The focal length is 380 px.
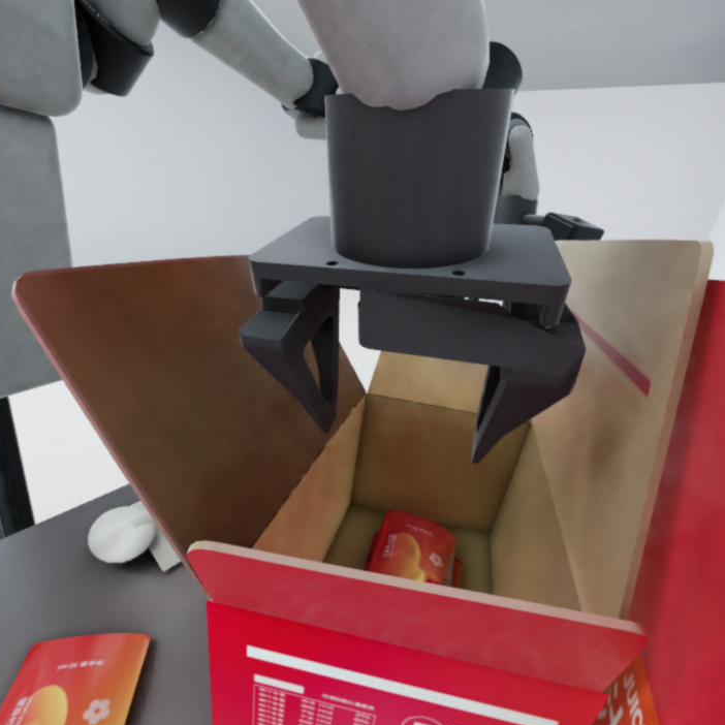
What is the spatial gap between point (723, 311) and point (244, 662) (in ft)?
0.677

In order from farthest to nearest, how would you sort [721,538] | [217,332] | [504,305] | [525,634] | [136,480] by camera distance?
[217,332]
[504,305]
[136,480]
[525,634]
[721,538]

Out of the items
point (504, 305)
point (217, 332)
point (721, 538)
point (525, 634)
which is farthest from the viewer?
point (217, 332)

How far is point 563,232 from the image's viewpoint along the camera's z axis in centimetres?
36.7

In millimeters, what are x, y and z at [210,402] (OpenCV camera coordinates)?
(-76, 20, 188)

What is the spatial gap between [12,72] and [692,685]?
535 mm

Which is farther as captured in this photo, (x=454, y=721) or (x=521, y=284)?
(x=454, y=721)

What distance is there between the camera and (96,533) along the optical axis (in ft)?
0.991

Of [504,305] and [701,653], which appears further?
[504,305]

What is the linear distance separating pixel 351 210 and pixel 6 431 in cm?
62.4

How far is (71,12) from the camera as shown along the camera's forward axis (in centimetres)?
33.6

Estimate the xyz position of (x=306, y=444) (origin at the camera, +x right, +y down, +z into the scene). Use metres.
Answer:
(-0.036, 0.052, 0.245)

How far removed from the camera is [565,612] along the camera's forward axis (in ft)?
0.343

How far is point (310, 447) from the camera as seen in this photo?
0.812 ft

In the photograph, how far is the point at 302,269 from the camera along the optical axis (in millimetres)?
124

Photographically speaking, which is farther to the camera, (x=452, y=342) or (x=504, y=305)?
(x=504, y=305)

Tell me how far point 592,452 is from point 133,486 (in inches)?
7.49

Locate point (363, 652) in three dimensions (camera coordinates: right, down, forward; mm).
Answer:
(0, 113, 149)

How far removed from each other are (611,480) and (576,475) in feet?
0.170

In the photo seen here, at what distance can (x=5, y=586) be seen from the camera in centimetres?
26.7

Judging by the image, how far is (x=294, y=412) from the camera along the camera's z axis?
0.247 meters

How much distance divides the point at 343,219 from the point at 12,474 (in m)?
0.657

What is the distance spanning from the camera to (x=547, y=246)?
0.135 m
